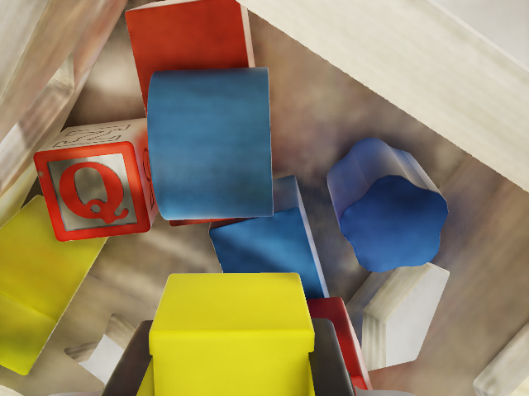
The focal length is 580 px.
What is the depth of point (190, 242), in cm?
21.0
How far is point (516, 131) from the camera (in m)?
0.058
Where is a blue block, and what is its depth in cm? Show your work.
Location: (192, 133)
Opposite edges: (206, 69), (212, 218)
Apparent size = sqrt((212 - 206)^2 + (218 - 69)^2) = 149 px
True size ≈ 3.9 cm
Depth = focal length * true size / apparent size = 580 * 3.9 / 149 = 15.2 cm
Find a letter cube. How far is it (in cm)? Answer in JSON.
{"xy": [116, 195], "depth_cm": 17.1}
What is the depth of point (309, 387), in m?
0.103
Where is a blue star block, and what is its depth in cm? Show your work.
Location: (369, 182)
Opposite edges: (340, 231), (431, 179)
Apparent size = sqrt((431 - 340)^2 + (231 - 179)^2) = 105 px
True size ≈ 3.1 cm
Depth = focal length * true size / apparent size = 580 * 3.1 / 105 = 17.1 cm
